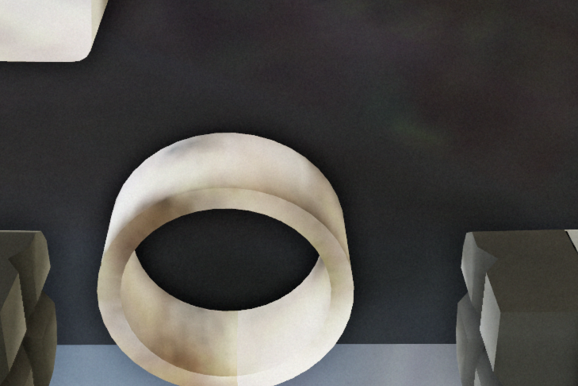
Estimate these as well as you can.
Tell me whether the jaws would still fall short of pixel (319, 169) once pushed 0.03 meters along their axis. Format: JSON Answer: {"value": false}
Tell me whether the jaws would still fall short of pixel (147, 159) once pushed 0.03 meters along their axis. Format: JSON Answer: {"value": false}
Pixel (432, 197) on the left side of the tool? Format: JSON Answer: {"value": false}
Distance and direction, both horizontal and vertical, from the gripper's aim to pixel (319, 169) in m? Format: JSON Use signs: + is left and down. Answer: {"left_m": -0.007, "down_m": -0.006}
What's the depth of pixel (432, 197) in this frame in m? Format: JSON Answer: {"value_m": 0.119}
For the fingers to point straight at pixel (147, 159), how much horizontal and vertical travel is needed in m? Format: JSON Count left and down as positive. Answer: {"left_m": 0.013, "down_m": -0.008}
